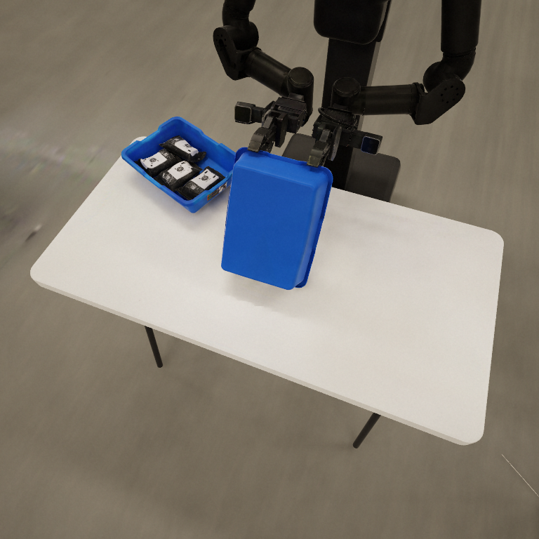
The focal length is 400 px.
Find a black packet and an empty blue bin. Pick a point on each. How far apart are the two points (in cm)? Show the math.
Black packet: pixel (194, 156), depth: about 124.8 cm
Empty blue bin: pixel (296, 195), depth: about 85.2 cm
Offset in the image plane: about 35.3 cm
Depth offset = 124.8 - 85.2 = 39.6 cm
Straight-line distance = sqrt(offset in the image plane^2 + depth offset^2) = sqrt(35.3^2 + 39.6^2) = 53.0 cm
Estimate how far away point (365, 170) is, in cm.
189.1
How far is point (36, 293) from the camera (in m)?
1.902
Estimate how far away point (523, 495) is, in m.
1.442
